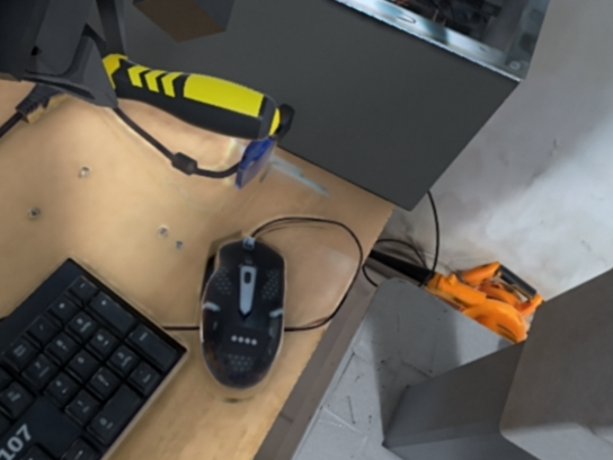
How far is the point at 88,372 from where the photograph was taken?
0.31 m

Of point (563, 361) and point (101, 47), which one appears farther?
point (563, 361)

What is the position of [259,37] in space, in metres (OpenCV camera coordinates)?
(-0.039, -0.147, 0.365)

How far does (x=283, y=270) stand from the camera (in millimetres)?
382

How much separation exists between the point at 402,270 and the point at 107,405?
0.96 meters

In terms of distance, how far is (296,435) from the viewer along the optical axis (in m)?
0.87

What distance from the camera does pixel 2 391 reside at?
0.967ft

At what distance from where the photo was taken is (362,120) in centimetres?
39.1

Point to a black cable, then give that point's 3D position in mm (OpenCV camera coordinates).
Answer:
(185,162), at (-102, -55, 382)

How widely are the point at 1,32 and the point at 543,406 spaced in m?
0.49

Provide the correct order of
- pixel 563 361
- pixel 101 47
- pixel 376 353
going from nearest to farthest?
1. pixel 101 47
2. pixel 563 361
3. pixel 376 353

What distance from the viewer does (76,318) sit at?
0.32m

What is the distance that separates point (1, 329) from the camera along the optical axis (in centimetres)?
31.1

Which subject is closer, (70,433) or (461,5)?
(70,433)

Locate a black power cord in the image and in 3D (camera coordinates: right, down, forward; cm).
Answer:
(40, 100), at (-24.3, -11.7, 40.6)

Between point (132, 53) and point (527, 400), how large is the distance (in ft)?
1.64

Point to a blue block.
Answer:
[250,158]

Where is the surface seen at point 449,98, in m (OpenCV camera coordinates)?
(0.095, -0.091, 0.345)

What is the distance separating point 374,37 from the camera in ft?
1.08

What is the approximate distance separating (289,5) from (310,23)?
0.063 feet
